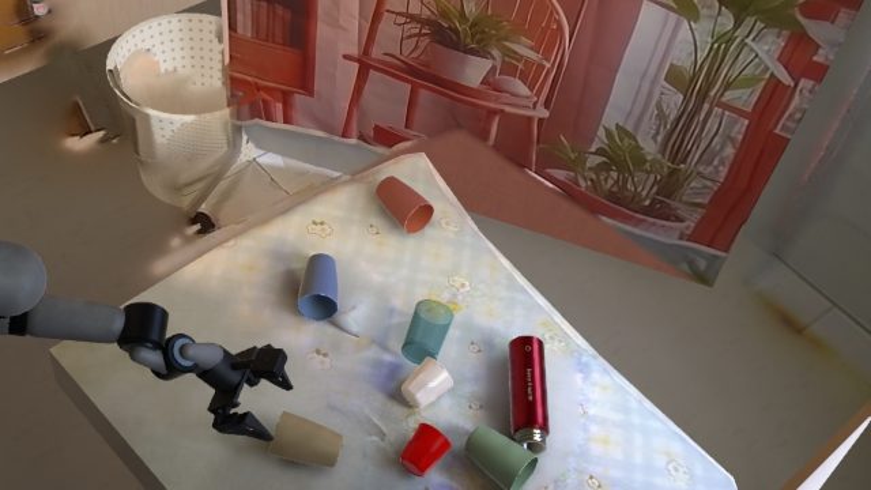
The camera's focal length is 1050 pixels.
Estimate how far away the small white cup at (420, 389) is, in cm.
180.0
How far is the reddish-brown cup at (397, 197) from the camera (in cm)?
201.5
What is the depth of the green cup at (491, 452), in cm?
172.6
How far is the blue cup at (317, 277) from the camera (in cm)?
188.1
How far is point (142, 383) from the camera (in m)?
1.70
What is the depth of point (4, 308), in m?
1.15
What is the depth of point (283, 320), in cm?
181.6
